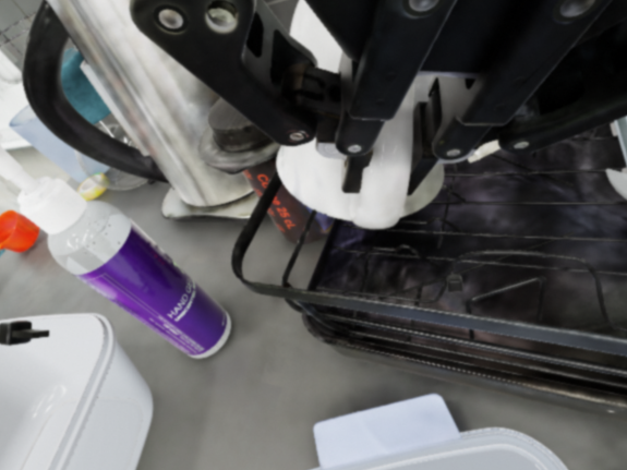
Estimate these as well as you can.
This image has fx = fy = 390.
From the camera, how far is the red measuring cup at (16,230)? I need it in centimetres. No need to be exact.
51 centimetres
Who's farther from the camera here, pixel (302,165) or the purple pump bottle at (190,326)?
the purple pump bottle at (190,326)
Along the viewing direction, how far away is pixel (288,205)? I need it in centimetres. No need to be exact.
32 centimetres
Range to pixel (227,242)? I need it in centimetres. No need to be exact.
40 centimetres
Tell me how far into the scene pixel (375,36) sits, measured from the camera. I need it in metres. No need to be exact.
0.07 metres
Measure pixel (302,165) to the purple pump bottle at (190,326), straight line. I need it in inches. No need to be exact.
7 inches
